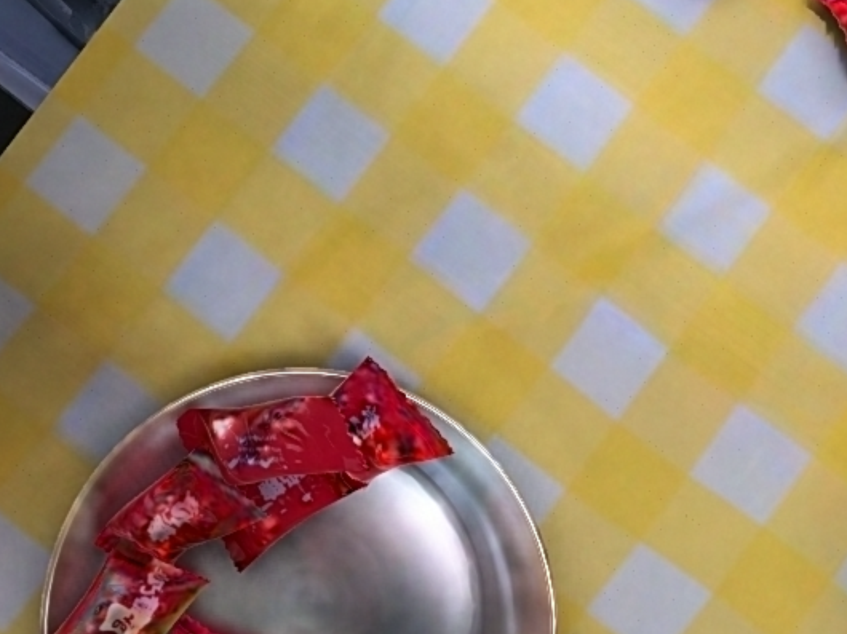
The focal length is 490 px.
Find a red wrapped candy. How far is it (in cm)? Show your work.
Position in the image: (258, 438)
Opposite edges: (267, 402), (275, 477)
Size in pixels = sqrt((275 - 267)^2 + (477 - 402)^2) = 75 px
True size: about 1.9 cm
Depth = focal length * true size / size in pixels = 490 * 1.9 / 75 = 12.4 cm
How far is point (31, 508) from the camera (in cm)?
14.9
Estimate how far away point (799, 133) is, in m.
0.15
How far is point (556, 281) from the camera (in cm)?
15.2
